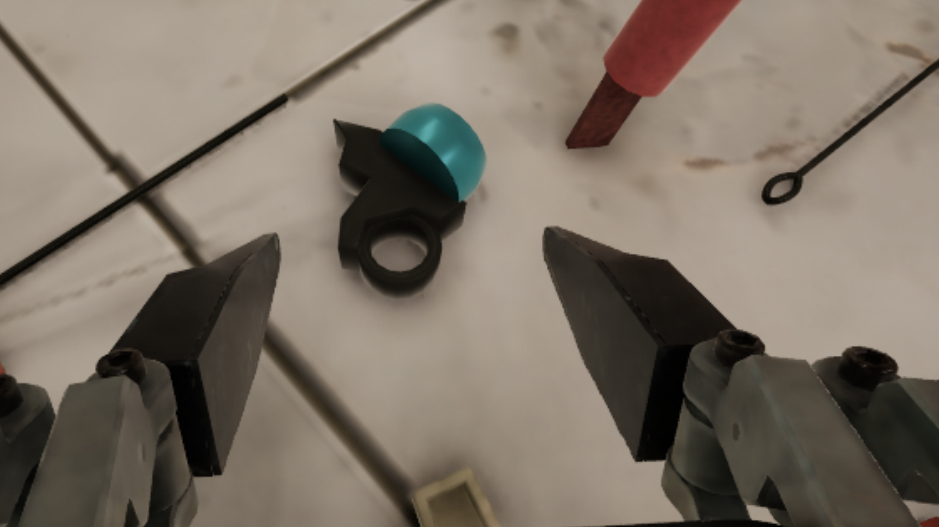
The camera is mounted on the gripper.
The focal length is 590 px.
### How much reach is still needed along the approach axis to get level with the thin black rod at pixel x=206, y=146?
~7.3 cm

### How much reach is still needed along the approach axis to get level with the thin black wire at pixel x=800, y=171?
~6.1 cm

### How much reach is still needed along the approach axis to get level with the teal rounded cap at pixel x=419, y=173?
~4.6 cm

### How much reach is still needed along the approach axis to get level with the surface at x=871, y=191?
~5.7 cm

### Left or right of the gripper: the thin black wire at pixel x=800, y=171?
right

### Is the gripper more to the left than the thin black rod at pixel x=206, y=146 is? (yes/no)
no

